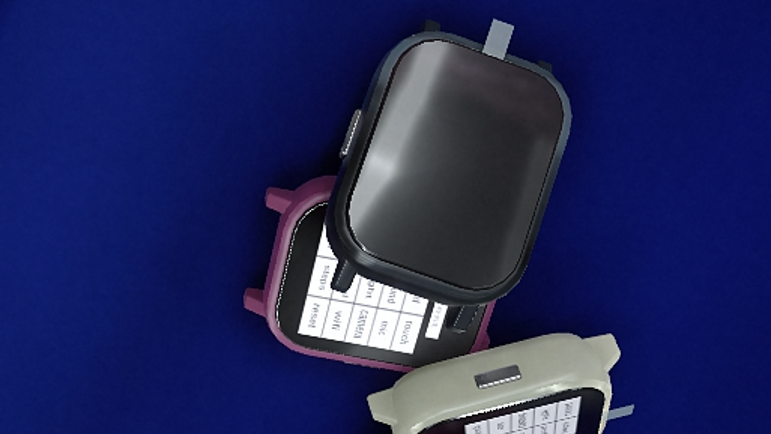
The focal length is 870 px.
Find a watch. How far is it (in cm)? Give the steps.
Location: (414, 156)
Endpoints: (407, 292), (493, 19)
Apparent size = √((493 - 407)² + (292 - 19)²) = 286 px
True size ≈ 5.7 cm
Depth = focal length · true size / apparent size = 870 · 5.7 / 286 = 17.3 cm
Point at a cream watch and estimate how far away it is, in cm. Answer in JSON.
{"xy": [568, 413], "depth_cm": 18.8}
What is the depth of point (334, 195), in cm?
16.8
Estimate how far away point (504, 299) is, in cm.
20.7
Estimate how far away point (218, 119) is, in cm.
19.0
